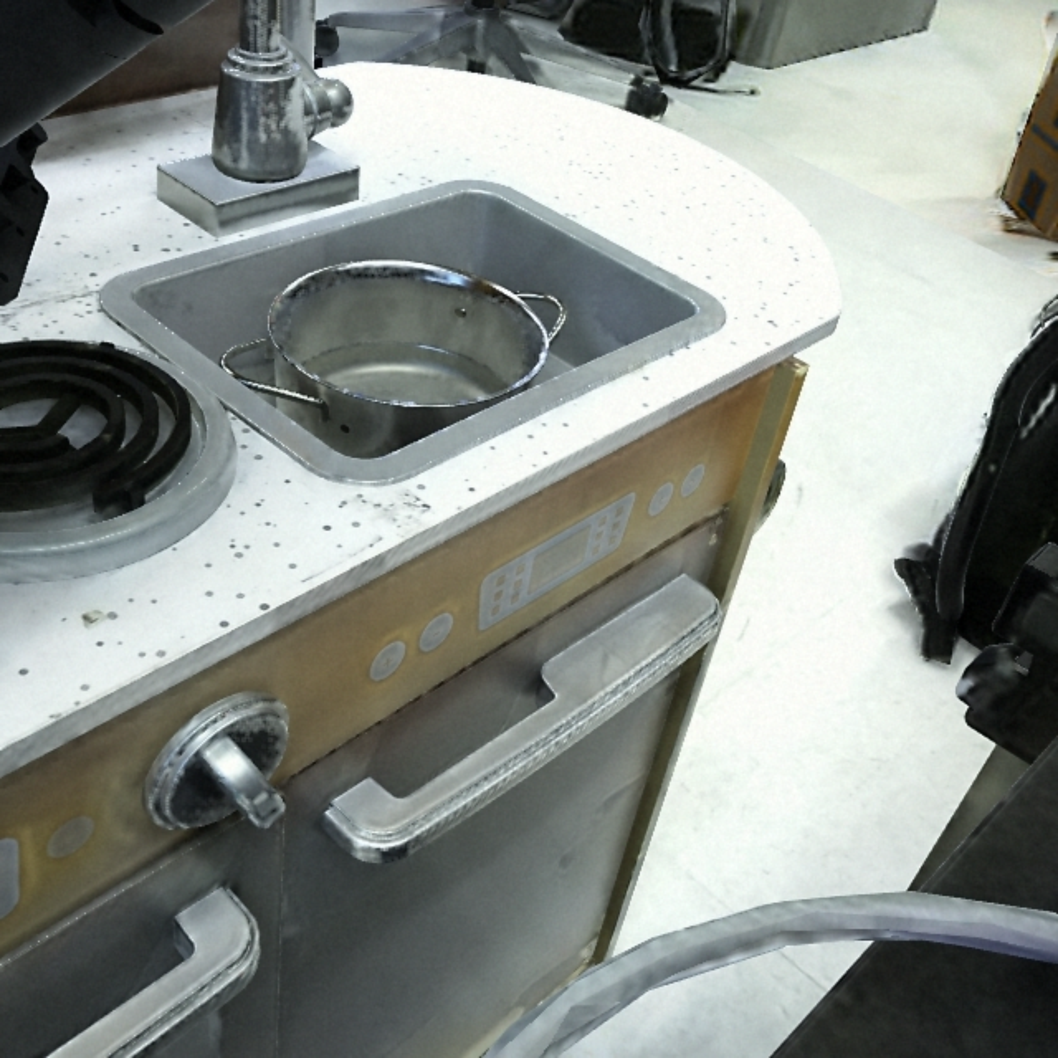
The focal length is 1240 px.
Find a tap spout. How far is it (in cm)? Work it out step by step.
Location: (257, 27)
Endpoints: (238, 26), (279, 26)
Size in pixels = 279 - 238 = 41 px
Real size ~ 1.9 cm
Depth = focal length * real size / size in pixels = 1240 * 1.9 / 41 = 57.5 cm
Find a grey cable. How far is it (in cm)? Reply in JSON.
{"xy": [711, 944], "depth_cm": 13.4}
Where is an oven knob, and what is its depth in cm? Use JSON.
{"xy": [210, 782], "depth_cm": 41.1}
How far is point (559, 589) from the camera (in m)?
0.56
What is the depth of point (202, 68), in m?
0.73
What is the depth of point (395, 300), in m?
0.62
